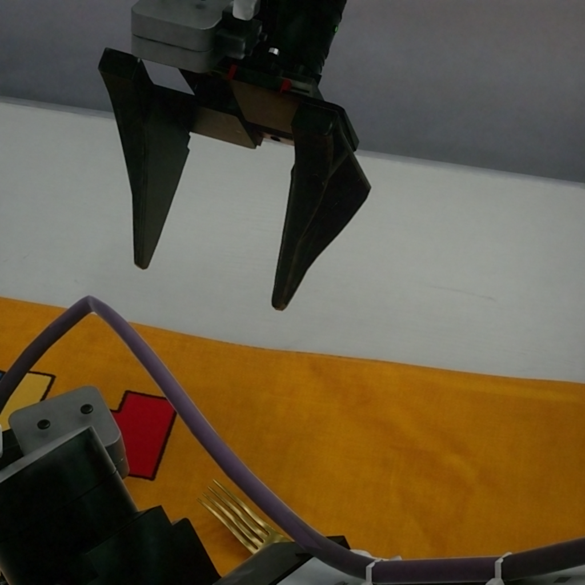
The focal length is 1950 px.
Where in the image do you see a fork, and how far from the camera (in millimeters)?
[277, 538], 1104 millimeters

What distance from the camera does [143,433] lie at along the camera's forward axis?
117.0cm

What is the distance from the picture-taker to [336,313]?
127.1 cm

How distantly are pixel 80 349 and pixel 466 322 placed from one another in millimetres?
251

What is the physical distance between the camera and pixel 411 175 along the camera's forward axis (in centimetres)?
139.4

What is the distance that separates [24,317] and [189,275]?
0.382ft

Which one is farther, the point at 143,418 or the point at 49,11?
the point at 49,11

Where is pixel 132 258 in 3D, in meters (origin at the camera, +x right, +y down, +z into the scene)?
(-0.107, -0.023, 1.304)

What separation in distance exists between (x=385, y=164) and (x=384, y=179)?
0.018m

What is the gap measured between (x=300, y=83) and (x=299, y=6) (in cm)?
5.4

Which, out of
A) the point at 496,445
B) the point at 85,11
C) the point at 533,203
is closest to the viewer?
the point at 496,445

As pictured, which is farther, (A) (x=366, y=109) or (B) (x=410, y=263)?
(A) (x=366, y=109)

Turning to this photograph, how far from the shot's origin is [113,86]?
0.975 m

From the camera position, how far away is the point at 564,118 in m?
1.442

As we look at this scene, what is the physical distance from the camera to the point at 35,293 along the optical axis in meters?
1.271

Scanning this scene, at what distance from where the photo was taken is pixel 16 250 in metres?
1.305

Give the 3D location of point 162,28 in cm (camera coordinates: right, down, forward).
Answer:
(-6.0, -12.2, 90.0)

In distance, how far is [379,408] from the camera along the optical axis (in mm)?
1197
